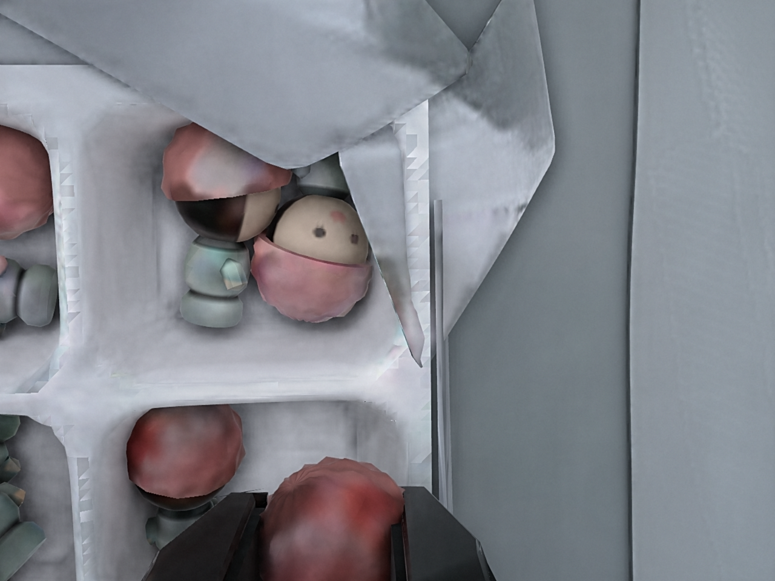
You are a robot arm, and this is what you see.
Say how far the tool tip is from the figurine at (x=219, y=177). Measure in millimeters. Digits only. 48
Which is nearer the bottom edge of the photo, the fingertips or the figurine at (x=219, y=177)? the fingertips
